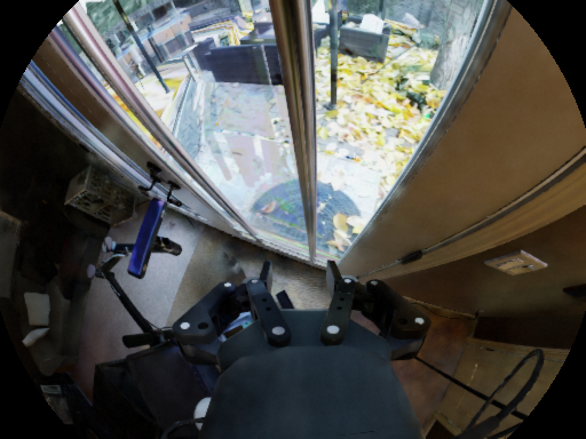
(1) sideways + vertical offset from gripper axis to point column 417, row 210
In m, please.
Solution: right: 0.183 and up: 0.037
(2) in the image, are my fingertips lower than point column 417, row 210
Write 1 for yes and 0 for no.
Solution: 1
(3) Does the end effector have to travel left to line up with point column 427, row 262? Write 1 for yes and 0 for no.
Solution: 0
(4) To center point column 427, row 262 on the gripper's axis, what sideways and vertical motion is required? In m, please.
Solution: right: 0.316 and down: 0.108
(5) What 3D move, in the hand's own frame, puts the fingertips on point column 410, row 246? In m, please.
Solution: right: 0.258, down: 0.065 and forward: 0.224
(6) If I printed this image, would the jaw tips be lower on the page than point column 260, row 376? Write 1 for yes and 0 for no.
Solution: 0
